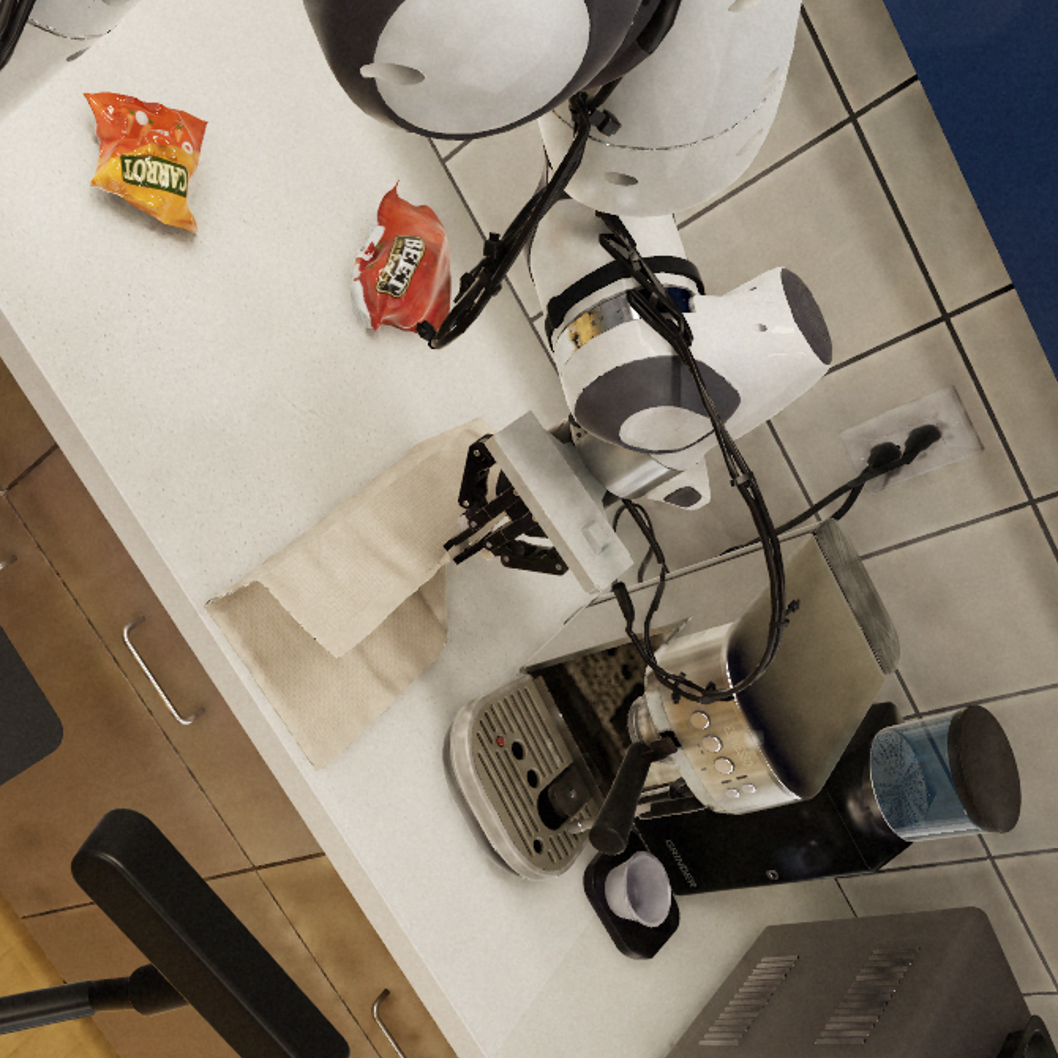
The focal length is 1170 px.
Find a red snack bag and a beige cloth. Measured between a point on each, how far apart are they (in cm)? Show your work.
Red snack bag: at (409, 245), depth ≈ 114.2 cm
Beige cloth: at (308, 640), depth ≈ 103.3 cm
Offset in the image plane ≈ 40.2 cm
Depth offset = 114.2 - 103.3 = 10.9 cm
Total distance = √(offset in the image plane² + depth offset²) = √(40.2² + 10.9²) = 41.7 cm
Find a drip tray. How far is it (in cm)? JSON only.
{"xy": [452, 752], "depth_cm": 108.4}
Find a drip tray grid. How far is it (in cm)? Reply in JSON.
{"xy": [547, 736], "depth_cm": 114.7}
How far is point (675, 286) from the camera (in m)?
0.712
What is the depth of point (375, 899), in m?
1.034
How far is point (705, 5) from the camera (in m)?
0.421
